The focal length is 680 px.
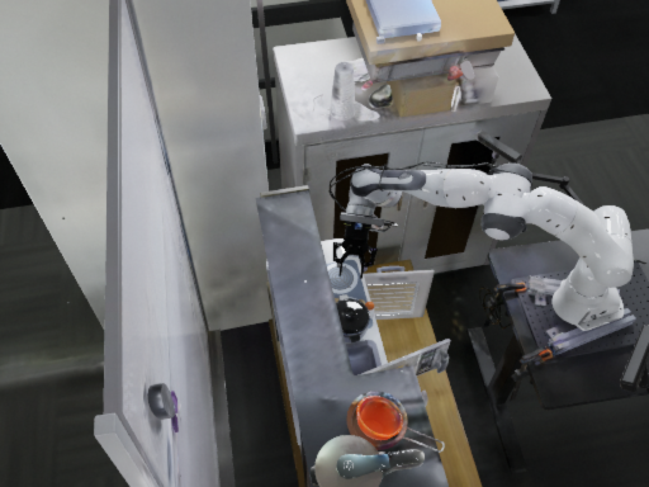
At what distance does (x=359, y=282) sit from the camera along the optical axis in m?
2.194

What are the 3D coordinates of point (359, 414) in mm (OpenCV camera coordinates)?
(76, 369, 1484)

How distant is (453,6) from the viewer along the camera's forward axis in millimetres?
2228

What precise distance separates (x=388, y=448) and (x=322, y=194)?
49.63 inches

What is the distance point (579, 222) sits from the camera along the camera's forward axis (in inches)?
71.79

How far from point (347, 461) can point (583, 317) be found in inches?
42.17

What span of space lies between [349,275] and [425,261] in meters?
0.991

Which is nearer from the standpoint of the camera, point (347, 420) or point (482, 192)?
point (347, 420)

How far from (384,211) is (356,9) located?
828mm

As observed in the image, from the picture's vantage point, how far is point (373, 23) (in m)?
2.175

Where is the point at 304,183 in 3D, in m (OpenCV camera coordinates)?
(-0.072, -0.220, 2.497)

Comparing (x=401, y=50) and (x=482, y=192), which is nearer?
(x=482, y=192)

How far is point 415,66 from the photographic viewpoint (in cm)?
219.4

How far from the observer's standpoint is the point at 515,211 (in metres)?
1.833

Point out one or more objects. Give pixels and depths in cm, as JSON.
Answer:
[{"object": "door", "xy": [418, 358], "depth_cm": 168.2}, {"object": "grey bin", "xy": [482, 60], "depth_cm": 223.8}, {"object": "light tan rectangular slab", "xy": [486, 32], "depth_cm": 215.6}]

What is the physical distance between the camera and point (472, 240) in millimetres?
3054

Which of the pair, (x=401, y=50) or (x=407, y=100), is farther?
(x=407, y=100)

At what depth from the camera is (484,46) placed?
217.3 cm
